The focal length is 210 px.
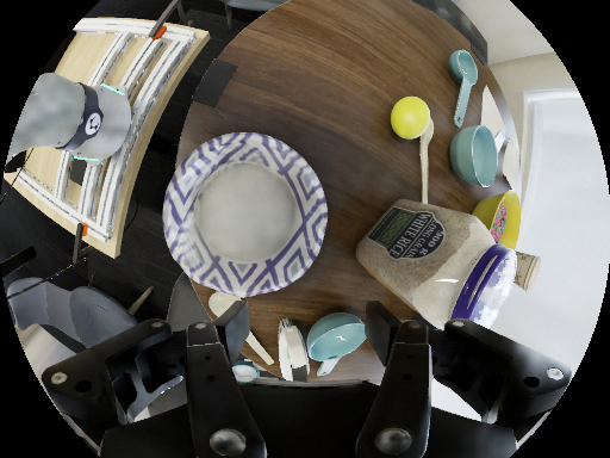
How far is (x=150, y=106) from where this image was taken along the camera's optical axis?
1.043 feet

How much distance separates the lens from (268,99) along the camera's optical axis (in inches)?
7.24

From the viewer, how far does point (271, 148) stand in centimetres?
16.3

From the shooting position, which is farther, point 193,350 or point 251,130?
point 251,130

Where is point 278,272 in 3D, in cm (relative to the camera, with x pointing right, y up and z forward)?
(-2.6, -4.3, 20.4)

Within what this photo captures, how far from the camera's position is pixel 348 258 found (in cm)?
25.1

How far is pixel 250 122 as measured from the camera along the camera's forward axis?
0.19 meters

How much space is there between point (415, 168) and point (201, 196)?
0.847 feet

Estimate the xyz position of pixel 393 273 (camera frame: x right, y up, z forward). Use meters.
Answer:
(0.080, -0.040, 0.176)

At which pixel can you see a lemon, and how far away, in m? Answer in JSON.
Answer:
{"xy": [403, 116], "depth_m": 0.188}

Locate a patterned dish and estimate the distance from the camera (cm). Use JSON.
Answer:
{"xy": [229, 243], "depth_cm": 21.0}

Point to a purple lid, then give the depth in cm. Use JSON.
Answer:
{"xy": [500, 272], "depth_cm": 11.2}

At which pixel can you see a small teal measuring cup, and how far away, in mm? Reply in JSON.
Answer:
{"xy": [464, 61], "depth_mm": 207}

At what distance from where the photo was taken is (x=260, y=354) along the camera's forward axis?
0.25 meters

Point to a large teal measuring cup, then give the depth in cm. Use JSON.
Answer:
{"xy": [470, 153], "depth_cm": 20.4}

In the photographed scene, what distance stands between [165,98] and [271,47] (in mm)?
341

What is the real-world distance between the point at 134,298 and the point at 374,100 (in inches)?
71.23

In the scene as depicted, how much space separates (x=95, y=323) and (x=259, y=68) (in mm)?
1542

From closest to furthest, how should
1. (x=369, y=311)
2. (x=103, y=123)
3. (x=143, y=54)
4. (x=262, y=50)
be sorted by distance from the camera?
(x=369, y=311) < (x=262, y=50) < (x=103, y=123) < (x=143, y=54)

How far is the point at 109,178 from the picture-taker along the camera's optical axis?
31.0 cm

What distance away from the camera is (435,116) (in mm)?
236

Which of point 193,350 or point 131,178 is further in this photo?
point 131,178

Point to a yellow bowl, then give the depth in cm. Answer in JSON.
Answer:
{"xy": [508, 240], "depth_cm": 30.0}
